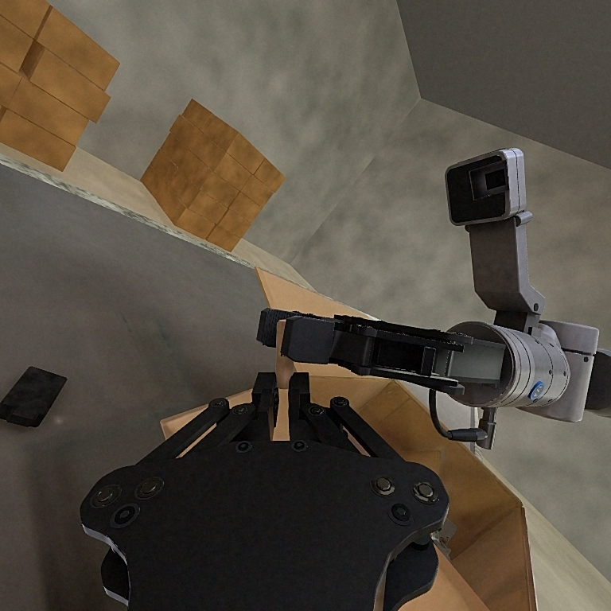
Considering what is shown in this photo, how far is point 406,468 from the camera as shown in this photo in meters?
0.08

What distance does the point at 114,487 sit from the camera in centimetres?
7.9

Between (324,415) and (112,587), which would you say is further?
(324,415)

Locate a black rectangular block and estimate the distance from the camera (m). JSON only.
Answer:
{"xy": [24, 410], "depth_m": 0.220}

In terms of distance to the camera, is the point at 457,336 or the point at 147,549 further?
the point at 457,336

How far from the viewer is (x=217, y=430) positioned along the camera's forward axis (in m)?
0.10

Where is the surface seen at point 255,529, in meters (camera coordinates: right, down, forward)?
(-0.011, 0.050, 0.069)

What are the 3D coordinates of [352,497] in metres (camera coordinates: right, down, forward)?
(0.012, 0.047, 0.076)

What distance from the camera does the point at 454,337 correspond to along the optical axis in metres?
0.13

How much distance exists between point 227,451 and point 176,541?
0.084 feet

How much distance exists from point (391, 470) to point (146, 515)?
0.06 meters

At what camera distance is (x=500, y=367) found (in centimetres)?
19.0

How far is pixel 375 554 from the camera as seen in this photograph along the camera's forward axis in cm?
6.3

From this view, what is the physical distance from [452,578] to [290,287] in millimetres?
296

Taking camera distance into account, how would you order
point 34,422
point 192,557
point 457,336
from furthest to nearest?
point 34,422, point 457,336, point 192,557

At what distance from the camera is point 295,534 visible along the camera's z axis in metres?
0.07

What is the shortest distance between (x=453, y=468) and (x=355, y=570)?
48.6 centimetres

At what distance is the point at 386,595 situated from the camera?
0.07 meters
